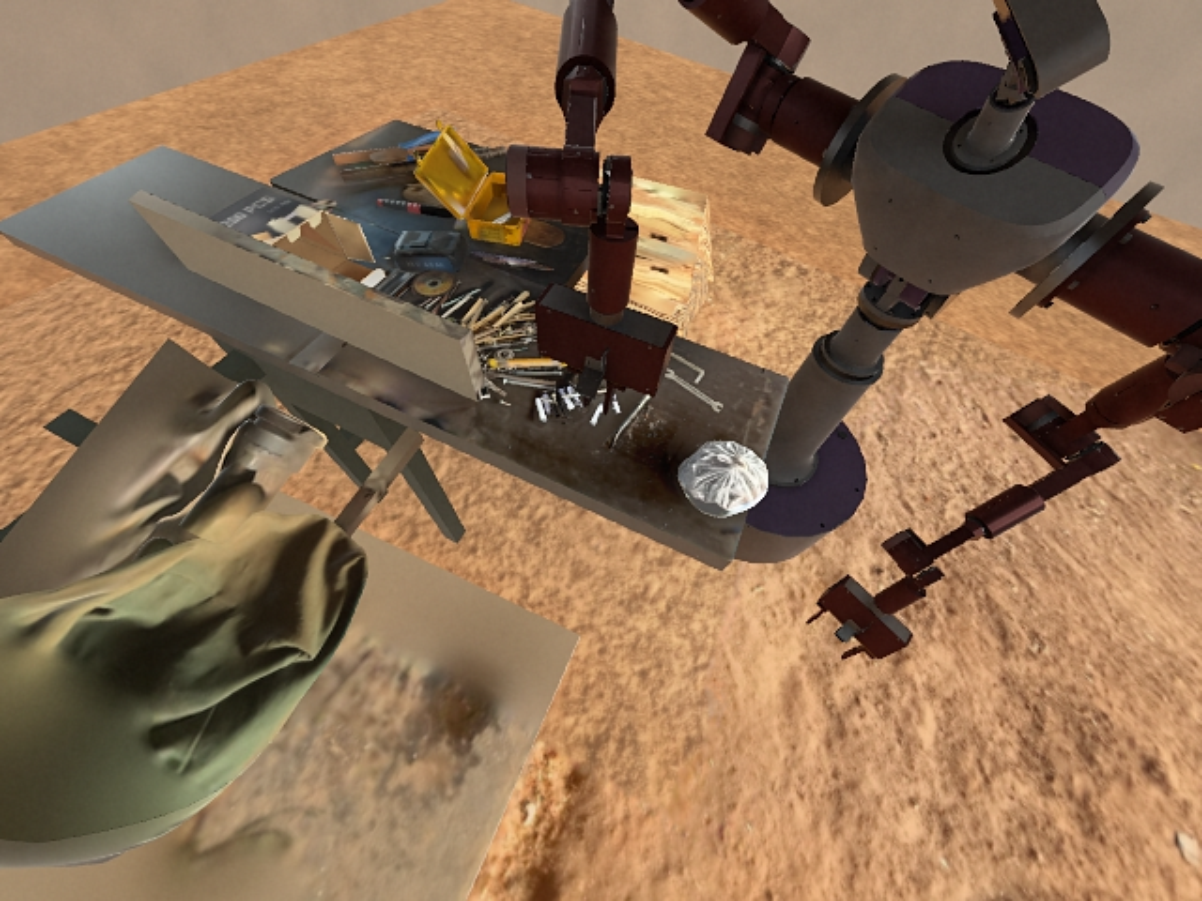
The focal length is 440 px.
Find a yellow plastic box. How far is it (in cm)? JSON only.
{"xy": [468, 173], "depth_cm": 88.7}
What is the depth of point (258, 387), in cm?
73.0
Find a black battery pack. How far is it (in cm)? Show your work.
Location: (429, 252)
Edges: (394, 251), (467, 251)
Size in pixels = 467 - 394 = 73 px
Real size ≈ 12.6 cm
Distance = focal length × real size / size in pixels = 440 × 12.6 / 73 = 75.9 cm
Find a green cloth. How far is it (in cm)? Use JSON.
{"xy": [151, 669], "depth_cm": 48.9}
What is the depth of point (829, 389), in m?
1.01
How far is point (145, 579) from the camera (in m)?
0.56
